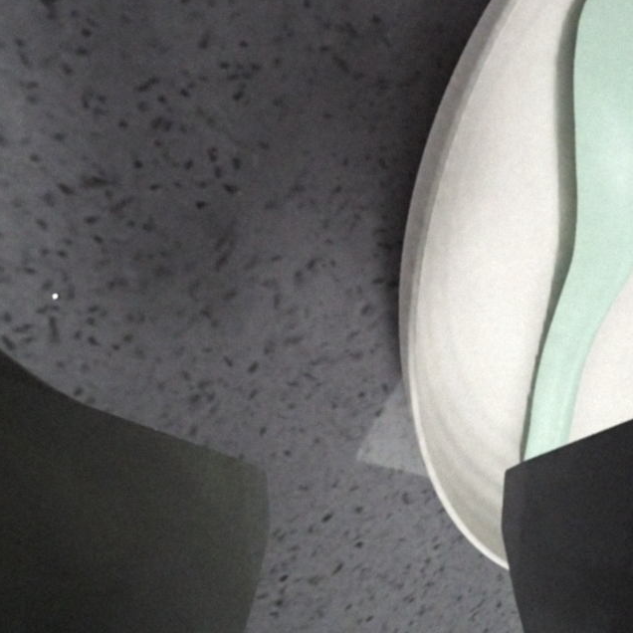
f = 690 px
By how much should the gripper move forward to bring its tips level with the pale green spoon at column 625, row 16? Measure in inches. 2.9 inches
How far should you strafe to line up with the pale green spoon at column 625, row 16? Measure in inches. right by 2.1 inches
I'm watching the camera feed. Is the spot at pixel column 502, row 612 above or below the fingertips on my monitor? below
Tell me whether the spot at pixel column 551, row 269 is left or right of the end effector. right
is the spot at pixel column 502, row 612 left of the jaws no
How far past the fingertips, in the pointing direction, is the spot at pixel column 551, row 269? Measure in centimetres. 8.6 centimetres
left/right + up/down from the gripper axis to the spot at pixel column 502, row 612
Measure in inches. right by 1.5 inches; down by 5.1 inches
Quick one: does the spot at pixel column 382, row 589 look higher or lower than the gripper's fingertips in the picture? lower
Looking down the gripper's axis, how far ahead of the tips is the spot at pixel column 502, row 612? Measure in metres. 0.094 metres
